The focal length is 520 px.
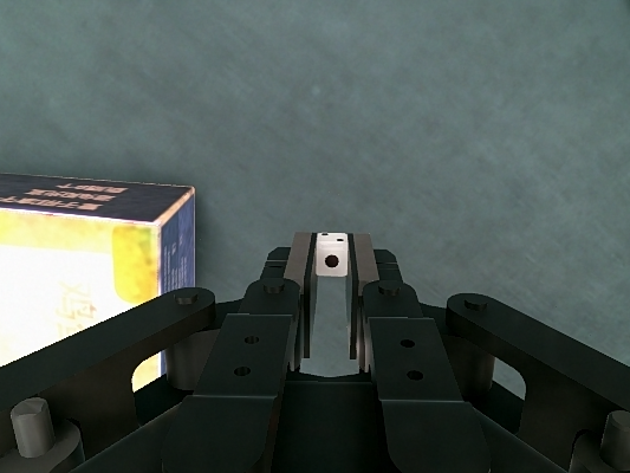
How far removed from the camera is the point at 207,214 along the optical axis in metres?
0.249

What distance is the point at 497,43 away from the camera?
217mm

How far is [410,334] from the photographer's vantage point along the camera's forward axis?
90 millimetres

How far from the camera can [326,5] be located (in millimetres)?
215

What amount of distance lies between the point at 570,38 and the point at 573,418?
182mm

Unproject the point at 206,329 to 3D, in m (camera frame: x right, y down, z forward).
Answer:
(-0.023, 0.020, 0.111)

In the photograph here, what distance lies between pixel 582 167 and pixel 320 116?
0.397 ft

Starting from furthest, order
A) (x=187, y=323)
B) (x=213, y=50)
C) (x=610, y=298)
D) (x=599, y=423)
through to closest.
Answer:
(x=610, y=298) → (x=213, y=50) → (x=187, y=323) → (x=599, y=423)

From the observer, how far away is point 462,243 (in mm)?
248

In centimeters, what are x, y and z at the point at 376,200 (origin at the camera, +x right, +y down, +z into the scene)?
(2.9, -1.7, 24.3)

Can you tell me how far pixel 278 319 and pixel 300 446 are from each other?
0.026m

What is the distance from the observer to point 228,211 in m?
0.248

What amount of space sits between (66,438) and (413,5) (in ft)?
0.650

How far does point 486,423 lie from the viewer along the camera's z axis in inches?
3.05

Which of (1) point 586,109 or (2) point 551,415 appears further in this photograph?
(1) point 586,109

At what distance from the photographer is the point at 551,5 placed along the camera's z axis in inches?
8.30

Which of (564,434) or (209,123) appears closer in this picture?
(564,434)

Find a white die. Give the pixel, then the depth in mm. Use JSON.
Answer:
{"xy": [330, 254], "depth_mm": 152}
